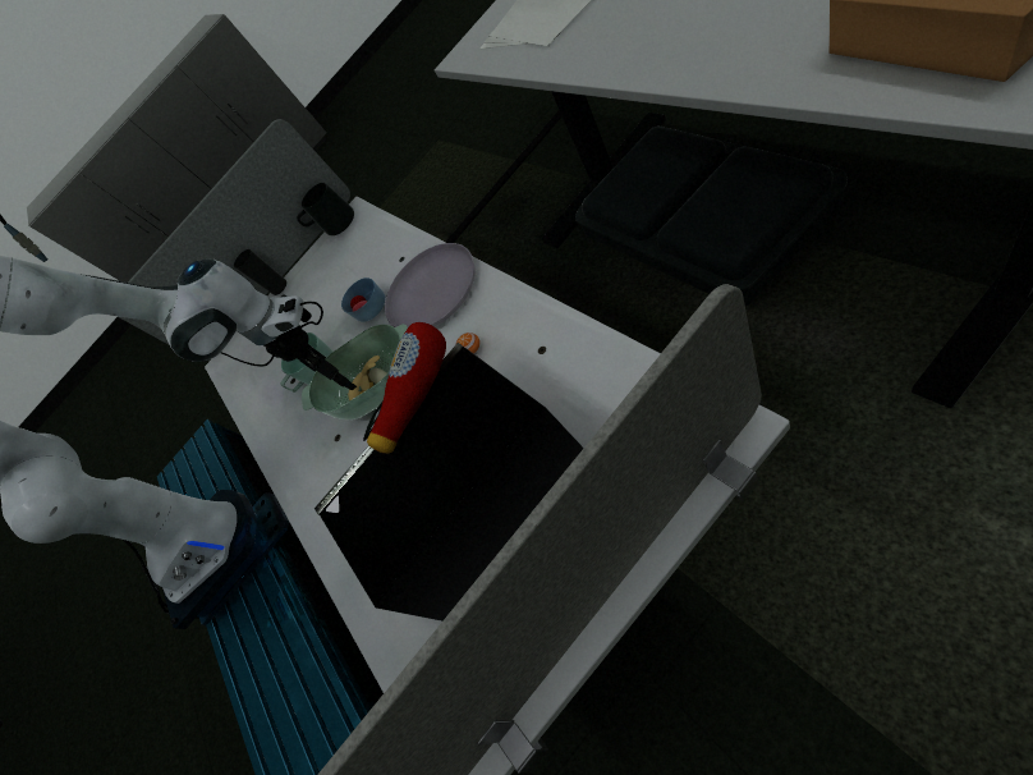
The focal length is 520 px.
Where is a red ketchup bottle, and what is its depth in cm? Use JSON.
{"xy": [416, 372], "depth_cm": 83.0}
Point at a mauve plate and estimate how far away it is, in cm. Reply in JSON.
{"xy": [417, 284], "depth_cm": 137.0}
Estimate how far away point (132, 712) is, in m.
1.979
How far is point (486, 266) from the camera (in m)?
1.275
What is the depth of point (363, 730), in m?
0.534
